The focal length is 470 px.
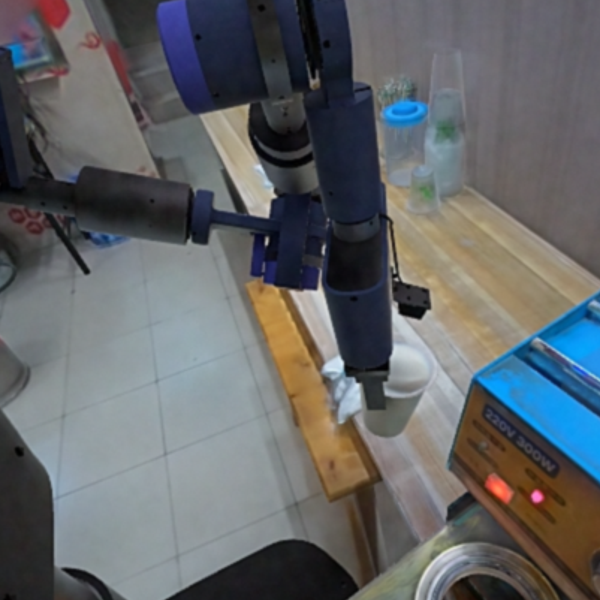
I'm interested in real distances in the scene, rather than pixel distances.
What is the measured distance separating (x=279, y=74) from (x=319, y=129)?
0.048 meters

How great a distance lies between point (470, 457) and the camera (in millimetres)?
395

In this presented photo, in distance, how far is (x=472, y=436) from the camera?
15.23 inches

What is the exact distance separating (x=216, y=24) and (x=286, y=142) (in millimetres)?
137

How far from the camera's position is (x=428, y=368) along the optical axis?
489 mm

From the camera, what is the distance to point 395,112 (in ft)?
4.240

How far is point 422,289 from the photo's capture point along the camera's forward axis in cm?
42.8

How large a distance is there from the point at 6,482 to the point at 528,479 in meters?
0.356

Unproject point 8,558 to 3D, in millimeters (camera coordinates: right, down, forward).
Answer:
(-157, 143, 271)

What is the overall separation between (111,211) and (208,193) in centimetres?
11.2

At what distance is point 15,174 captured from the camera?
1.846ft

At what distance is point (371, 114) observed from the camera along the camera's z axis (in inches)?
12.23

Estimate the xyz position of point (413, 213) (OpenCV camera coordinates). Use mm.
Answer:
(323, -234, 1264)

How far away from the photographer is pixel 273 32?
26.2 cm

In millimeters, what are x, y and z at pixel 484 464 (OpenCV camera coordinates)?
(160, 140, 381)

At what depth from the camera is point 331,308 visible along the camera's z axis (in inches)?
13.52
